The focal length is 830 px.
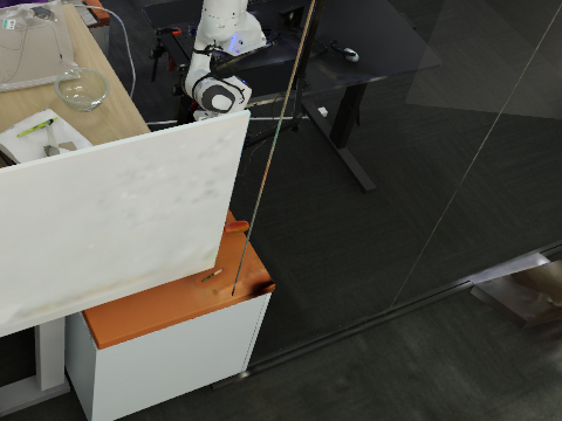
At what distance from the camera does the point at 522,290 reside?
3.429 meters

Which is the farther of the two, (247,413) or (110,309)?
(247,413)

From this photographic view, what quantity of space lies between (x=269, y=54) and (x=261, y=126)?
860 mm

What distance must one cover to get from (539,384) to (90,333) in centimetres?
178.8

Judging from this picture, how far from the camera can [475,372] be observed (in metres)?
3.187

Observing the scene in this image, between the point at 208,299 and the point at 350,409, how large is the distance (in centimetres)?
81.0

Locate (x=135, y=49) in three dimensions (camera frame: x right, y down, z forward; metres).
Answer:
(-0.715, -0.789, 4.027)

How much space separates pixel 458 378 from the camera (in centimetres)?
315.3

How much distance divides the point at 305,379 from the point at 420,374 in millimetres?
455

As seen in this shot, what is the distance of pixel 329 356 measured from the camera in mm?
3099

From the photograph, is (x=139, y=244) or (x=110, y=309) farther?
(x=110, y=309)

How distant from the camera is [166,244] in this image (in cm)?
227.7

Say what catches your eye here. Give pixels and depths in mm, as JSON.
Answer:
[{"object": "white packaging", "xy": [33, 146], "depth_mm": 2462}, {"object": "clear bowl", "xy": [90, 89], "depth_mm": 2715}]

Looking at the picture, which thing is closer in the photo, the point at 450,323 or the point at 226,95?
the point at 226,95

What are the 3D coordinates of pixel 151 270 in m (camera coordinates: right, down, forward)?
(-0.368, 0.171, 2.337)

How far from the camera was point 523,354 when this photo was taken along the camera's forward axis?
3289 millimetres

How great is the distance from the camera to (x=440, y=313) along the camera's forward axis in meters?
3.338

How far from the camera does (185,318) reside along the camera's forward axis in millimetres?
2440
